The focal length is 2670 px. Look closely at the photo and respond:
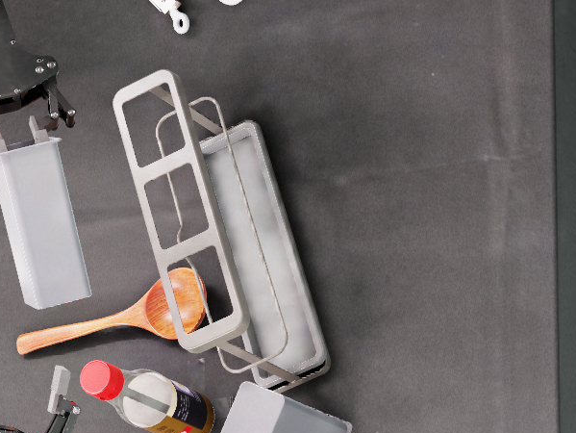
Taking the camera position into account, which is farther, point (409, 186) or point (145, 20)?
point (145, 20)

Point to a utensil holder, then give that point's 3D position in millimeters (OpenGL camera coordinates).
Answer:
(198, 340), at (-70, -97, -2099)

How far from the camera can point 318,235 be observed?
2261mm

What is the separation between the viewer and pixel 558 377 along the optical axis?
2.133m

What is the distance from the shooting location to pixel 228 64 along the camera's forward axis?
7.696 feet

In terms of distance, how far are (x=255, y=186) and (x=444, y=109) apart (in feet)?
0.591

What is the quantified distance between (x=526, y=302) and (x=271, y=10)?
0.372 m

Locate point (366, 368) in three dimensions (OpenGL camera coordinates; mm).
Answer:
(65, -125, -2208)

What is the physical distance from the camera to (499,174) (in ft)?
7.226

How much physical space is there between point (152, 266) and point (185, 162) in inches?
7.86

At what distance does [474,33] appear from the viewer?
224.8cm

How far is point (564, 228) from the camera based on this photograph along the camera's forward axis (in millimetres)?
2187

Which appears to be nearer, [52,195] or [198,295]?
[52,195]

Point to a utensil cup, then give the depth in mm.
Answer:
[31, 236], 1966 mm

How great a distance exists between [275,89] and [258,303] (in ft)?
0.631

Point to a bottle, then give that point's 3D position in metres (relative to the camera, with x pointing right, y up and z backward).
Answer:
(160,414), at (-0.104, -0.161, -2.176)

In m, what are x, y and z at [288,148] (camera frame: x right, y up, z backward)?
(0.001, 0.058, -2.296)

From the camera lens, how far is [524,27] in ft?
7.314

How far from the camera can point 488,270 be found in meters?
2.184

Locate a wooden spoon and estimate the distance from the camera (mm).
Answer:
(153, 304), 2302 mm

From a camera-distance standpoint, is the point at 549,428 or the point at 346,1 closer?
the point at 549,428
